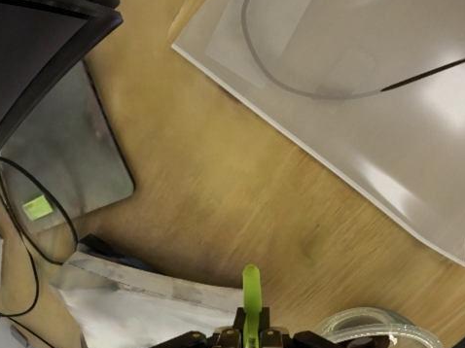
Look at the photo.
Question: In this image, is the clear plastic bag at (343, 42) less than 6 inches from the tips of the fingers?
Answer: No.

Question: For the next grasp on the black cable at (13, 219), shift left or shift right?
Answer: Left.

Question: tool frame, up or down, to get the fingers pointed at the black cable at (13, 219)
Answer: Up.

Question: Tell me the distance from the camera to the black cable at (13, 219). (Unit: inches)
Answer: 13.4 inches.

